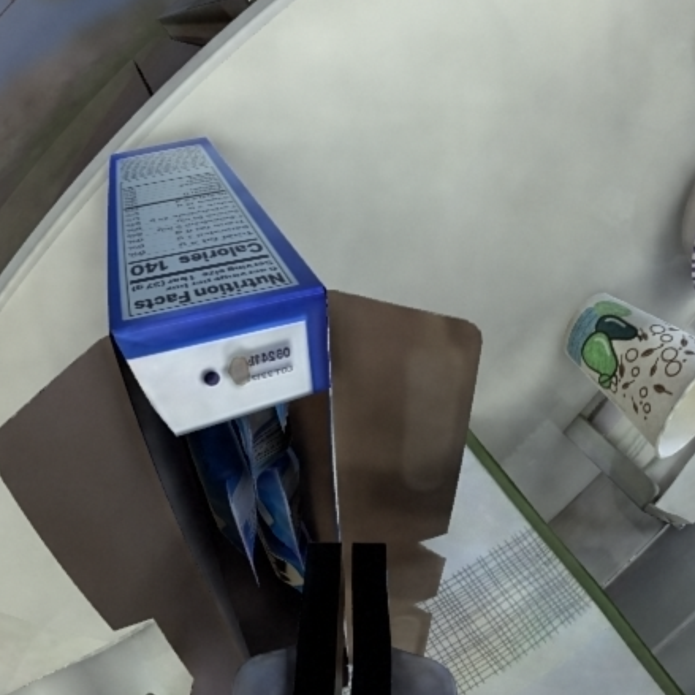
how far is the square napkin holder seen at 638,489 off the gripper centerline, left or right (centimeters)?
right 23.5 cm

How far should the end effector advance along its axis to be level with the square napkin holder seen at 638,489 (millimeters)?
184 mm

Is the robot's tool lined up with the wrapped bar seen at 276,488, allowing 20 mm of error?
no

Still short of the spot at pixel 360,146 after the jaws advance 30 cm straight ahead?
no

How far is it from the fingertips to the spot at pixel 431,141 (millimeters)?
206 mm

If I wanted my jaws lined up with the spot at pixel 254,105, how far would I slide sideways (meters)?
left 0.043 m

